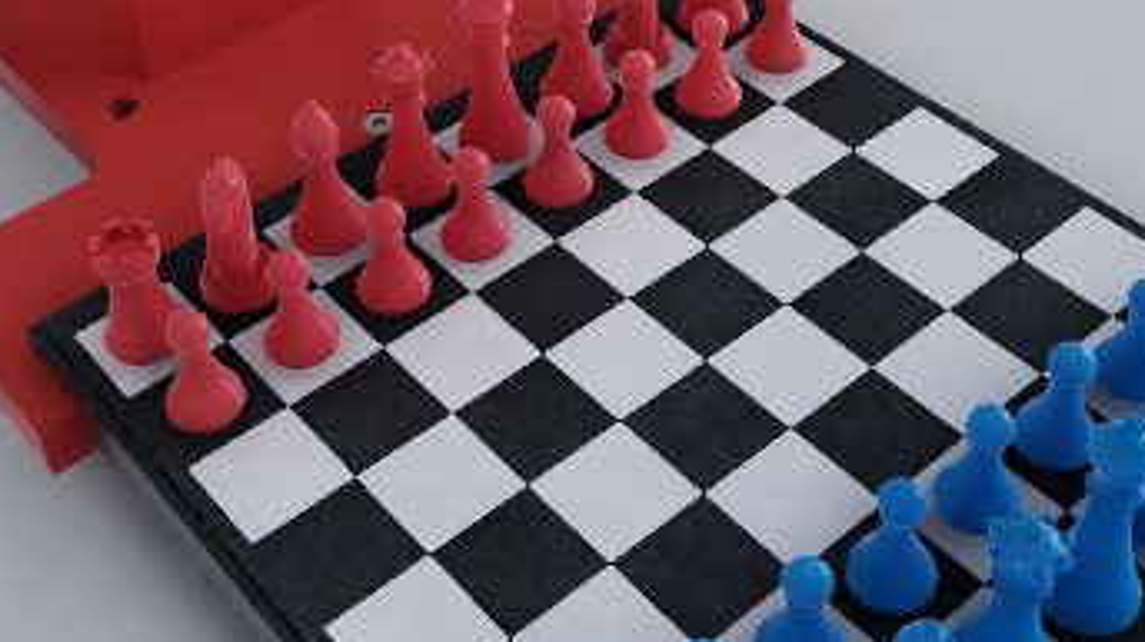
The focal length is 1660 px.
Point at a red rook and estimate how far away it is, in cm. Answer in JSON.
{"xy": [144, 297], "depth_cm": 30.8}
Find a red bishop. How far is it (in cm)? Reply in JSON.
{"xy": [587, 74], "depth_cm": 36.2}
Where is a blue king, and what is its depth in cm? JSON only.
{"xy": [1110, 603], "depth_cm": 25.9}
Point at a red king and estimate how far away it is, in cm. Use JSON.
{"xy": [490, 14], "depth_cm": 33.3}
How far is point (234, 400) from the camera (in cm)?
30.3
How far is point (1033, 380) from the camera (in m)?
0.303
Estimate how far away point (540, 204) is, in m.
0.344
